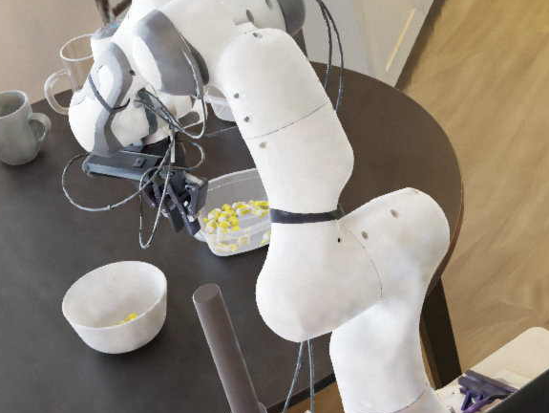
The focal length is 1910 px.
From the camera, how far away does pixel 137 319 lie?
9.158 ft

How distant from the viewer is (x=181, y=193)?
282.9 centimetres

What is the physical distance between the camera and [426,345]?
350.7 cm

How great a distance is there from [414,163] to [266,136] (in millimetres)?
945

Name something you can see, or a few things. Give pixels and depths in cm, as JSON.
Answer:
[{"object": "gray mug", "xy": [11, 137], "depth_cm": 331.8}, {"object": "bowl", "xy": [113, 291], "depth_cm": 293.1}]

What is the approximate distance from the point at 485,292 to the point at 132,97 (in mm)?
1560

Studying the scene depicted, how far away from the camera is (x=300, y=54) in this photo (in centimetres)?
220.1

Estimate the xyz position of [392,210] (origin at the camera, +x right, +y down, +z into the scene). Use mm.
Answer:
(140, 5, 2260)

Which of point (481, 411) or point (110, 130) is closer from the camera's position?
point (481, 411)

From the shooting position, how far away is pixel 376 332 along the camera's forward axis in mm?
2302

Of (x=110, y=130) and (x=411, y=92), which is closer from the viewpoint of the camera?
(x=110, y=130)

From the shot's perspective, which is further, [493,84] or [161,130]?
[493,84]

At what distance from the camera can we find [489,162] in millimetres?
4371

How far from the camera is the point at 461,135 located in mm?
4483

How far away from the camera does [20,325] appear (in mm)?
2973

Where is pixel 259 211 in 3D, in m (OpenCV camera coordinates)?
(-0.024, 0.008, 3.059)

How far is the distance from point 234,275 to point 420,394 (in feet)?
2.18

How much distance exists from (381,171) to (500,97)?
1532 millimetres
